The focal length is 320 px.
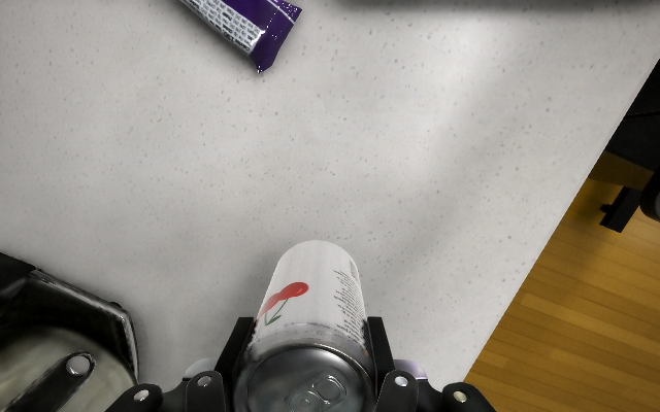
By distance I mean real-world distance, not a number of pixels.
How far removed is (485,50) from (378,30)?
7.8 cm

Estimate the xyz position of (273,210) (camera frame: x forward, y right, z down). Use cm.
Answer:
(25.9, -4.6, 0.4)

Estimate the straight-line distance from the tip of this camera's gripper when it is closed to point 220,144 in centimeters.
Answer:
15.8

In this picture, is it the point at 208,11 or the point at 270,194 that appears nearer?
the point at 208,11

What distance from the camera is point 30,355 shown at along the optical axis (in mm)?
232

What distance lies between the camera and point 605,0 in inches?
8.67

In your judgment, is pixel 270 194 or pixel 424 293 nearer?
pixel 270 194

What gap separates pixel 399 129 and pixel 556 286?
1311 mm

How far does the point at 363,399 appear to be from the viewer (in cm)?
12.3

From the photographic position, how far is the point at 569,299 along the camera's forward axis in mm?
1220

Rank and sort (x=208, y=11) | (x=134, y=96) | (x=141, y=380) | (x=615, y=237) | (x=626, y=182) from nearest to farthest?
(x=208, y=11) < (x=134, y=96) < (x=141, y=380) < (x=626, y=182) < (x=615, y=237)

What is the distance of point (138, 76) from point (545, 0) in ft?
0.967

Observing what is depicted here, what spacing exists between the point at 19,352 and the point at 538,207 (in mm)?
411

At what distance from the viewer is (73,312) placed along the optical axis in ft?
0.889

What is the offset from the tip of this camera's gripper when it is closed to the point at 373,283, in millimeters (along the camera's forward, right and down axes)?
(113, 48, 5)

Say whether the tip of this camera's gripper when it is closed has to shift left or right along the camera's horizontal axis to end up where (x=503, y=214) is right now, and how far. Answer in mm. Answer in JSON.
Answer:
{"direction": "right", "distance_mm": 152}

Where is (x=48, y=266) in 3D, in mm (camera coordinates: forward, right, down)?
(272, -241, 52)

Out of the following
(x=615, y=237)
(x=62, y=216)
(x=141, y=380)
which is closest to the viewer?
(x=62, y=216)

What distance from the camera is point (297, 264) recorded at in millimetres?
175

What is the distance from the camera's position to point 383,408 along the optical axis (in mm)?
100

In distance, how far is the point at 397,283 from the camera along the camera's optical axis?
27.5 centimetres

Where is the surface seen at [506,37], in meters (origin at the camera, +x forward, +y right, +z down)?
(0.226, 0.126, -0.120)

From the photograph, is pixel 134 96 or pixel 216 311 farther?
pixel 216 311

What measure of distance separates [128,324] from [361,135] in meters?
0.253

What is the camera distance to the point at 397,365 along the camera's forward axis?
0.414 feet

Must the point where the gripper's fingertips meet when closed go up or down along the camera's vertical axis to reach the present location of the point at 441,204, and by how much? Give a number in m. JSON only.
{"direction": "up", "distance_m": 0.064}

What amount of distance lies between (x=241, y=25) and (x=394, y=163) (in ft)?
0.471
